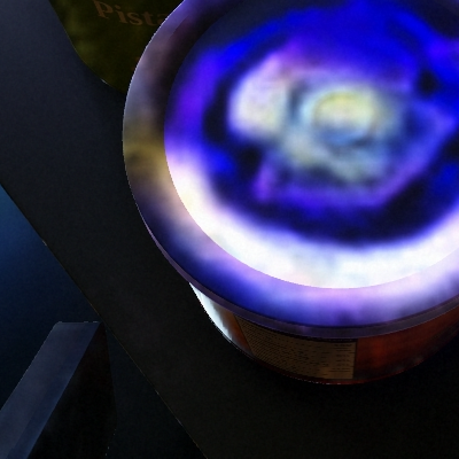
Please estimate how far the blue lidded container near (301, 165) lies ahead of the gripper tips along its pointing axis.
About 2.2 cm, forward only.
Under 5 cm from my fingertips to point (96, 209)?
No
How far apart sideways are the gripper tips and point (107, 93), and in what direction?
7.3 cm left, approximately.
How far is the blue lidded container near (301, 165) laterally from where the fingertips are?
1.1 cm left, more or less.
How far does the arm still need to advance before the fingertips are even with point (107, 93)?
That'd be 10.5 cm.
